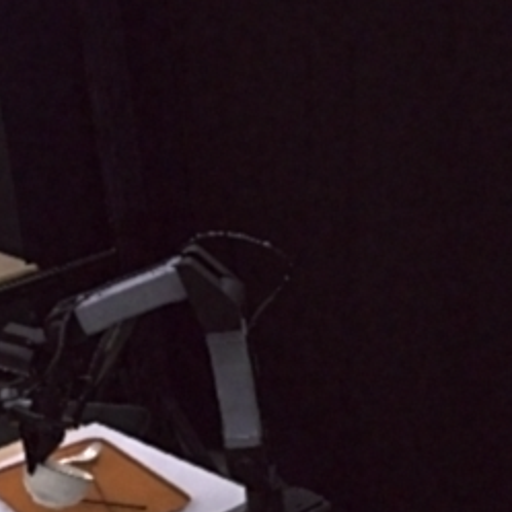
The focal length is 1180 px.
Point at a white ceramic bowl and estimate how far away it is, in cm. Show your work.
Location: (56, 490)
Edge pixels: (24, 475), (86, 495)
Span in the image = sqrt((86 - 24)**2 + (495 - 475)**2) = 65 px
True span ~ 10.6 cm
Distance from the camera = focal length * true span / span in the image = 1180 * 10.6 / 65 = 192.4 cm
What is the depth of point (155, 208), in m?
3.32
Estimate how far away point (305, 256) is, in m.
2.82
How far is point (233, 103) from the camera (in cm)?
295.6
